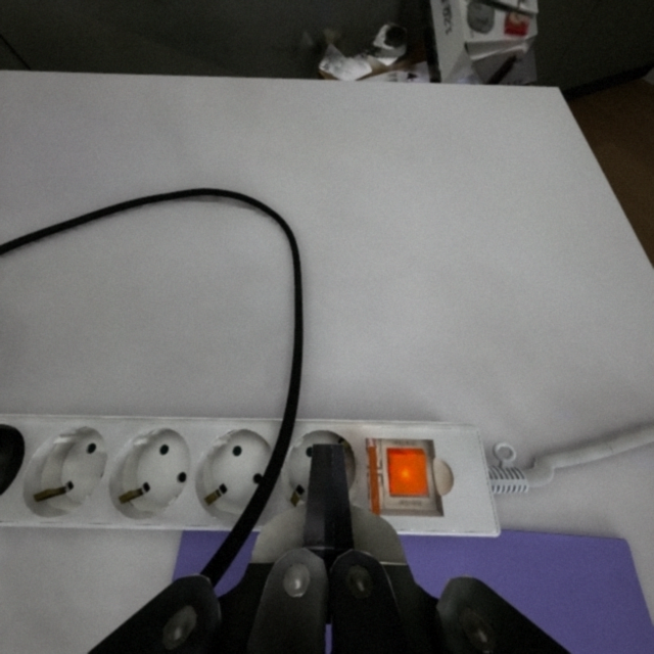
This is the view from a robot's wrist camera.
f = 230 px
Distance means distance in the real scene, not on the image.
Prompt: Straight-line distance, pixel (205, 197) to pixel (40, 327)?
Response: 17.6 centimetres.

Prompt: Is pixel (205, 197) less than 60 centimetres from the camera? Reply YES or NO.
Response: YES.

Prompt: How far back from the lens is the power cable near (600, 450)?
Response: 14.3 centimetres.

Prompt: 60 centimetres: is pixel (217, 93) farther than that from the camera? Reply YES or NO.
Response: NO.

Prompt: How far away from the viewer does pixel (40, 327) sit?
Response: 18.2 centimetres.

